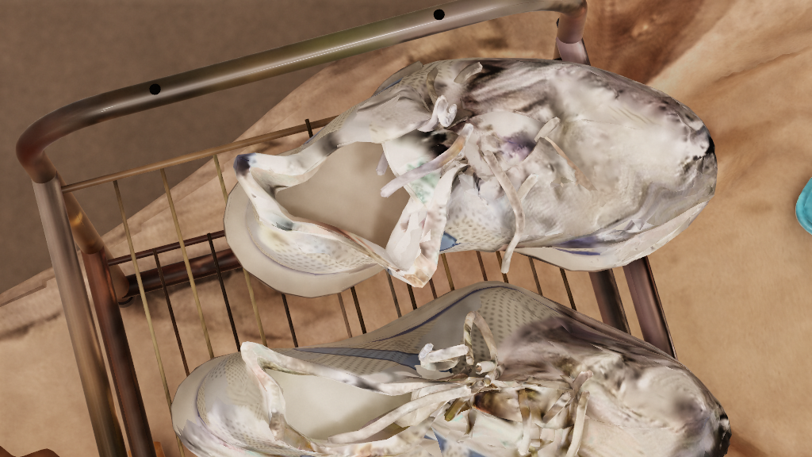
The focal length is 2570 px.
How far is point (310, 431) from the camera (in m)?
1.28
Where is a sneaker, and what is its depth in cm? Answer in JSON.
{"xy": [503, 160], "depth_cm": 128.4}
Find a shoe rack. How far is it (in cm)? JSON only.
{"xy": [78, 310], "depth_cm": 134.0}
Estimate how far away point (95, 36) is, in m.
2.53
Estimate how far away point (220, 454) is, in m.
1.29
